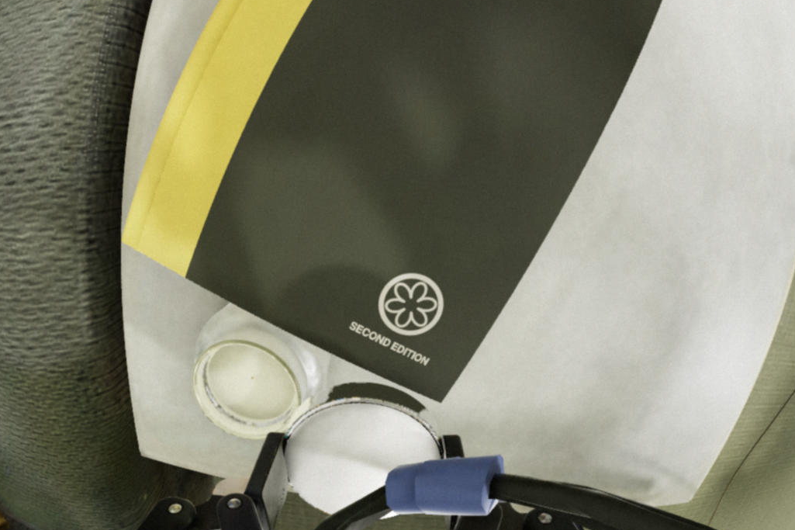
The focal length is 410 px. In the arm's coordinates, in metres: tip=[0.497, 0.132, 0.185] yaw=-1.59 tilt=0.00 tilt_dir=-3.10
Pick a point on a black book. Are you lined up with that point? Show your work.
Black book: at (470, 75)
Where the gripper would land: (369, 343)
Offset right in the image ≈ 0.040 m
Offset up in the image ≈ 0.143 m
Image right, in the arm's axes = (cos(yaw), sin(yaw)) = (cos(-1.59), sin(-1.59)) = (-0.019, -1.000)
Image up, in the arm's axes = (-sin(yaw), cos(yaw)) = (1.000, -0.019)
Move = offset right × image right + offset up × image up = 0.040 × (-0.019, -1.000) + 0.143 × (1.000, -0.019) = (0.142, -0.043) m
New position = tip + move = (0.497, 0.132) + (0.142, -0.043) = (0.639, 0.089) m
Length of the move = √(0.142² + (-0.043)²) = 0.148 m
Lined up (within 0.02 m)? 0.148 ≥ 0.02, so no
